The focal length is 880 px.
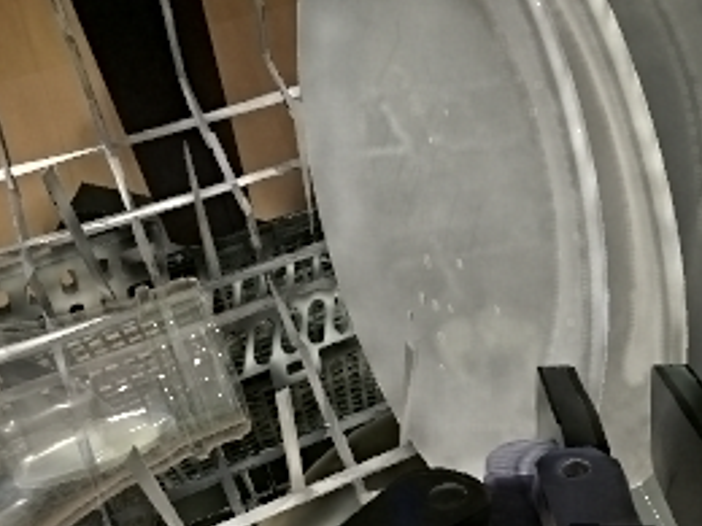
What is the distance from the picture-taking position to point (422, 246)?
29.4cm

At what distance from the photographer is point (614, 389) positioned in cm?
23.4

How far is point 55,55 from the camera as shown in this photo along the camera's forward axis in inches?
47.91

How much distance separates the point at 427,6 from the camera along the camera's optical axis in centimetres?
24.7

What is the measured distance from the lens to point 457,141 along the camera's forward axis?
9.82 inches

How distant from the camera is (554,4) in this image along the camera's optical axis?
0.20 meters

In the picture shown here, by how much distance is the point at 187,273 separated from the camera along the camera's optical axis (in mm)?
556

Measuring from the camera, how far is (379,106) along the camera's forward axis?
302mm

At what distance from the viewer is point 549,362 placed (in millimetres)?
222

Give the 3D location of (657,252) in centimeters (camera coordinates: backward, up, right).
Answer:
(-17.1, 0.2, 6.2)

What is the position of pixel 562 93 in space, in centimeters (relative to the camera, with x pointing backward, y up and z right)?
(-17.1, 3.4, 4.3)

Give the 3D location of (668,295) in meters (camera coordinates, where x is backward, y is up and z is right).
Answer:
(-0.172, -0.006, 0.064)

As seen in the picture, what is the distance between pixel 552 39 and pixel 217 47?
1.10 metres
